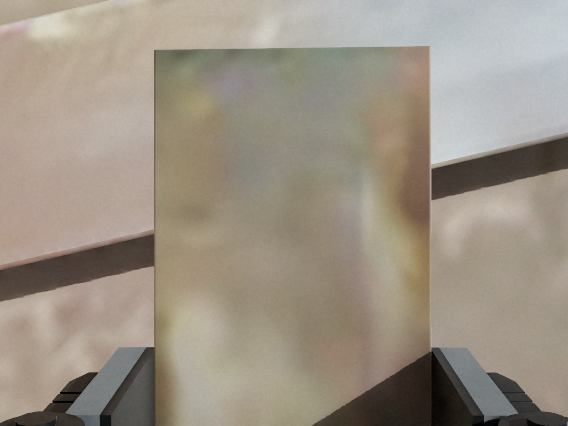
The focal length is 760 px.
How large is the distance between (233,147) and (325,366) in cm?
4.3

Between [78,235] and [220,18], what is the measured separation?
0.083m

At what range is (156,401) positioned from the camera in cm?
13.7

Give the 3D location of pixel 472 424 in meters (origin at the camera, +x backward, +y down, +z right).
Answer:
(-0.105, 0.029, 0.026)

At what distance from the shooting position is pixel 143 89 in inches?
9.63

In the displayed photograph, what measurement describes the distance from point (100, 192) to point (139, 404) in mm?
130

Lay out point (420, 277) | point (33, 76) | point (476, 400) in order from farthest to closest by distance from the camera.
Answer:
point (33, 76) → point (420, 277) → point (476, 400)

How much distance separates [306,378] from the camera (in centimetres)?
13.7

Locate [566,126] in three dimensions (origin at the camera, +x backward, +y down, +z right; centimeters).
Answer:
(-24.7, -2.8, 9.2)

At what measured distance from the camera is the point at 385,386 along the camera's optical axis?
0.449ft

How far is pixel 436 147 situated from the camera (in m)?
0.246

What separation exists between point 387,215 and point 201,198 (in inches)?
1.32

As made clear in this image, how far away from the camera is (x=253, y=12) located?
24.5 centimetres

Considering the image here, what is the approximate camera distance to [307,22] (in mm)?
245

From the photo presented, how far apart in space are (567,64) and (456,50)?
3.6 cm

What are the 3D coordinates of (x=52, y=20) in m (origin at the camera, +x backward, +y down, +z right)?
(-0.245, -0.061, -0.074)

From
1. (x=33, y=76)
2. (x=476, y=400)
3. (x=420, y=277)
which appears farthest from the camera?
(x=33, y=76)

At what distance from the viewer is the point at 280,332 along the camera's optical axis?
0.450 ft

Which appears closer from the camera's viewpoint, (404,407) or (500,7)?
(404,407)

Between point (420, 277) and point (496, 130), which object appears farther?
point (496, 130)

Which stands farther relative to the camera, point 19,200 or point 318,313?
point 19,200

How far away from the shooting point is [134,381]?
0.398ft
